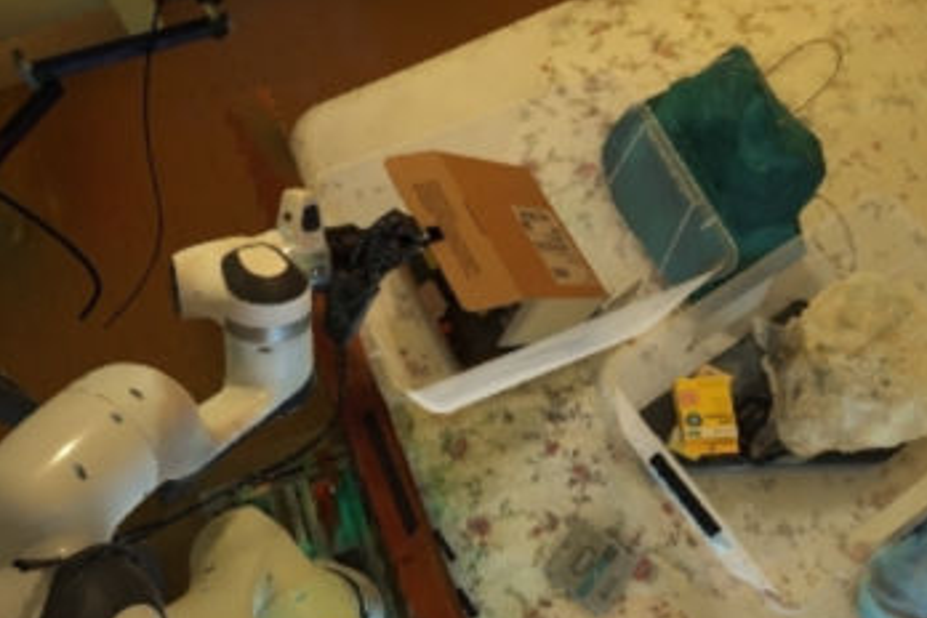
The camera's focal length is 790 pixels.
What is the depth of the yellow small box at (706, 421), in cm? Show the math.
Physical size ≈ 10.9 cm
Edge pixels: (699, 378), (711, 452)
Size in the image = √((711 - 699)² + (452 - 378)²) = 75 px
Depth = focal length · physical size / size in the image = 790 · 10.9 / 75 = 114.8 cm
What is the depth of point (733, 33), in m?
1.574
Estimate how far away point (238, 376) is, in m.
0.860
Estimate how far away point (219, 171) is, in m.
2.415
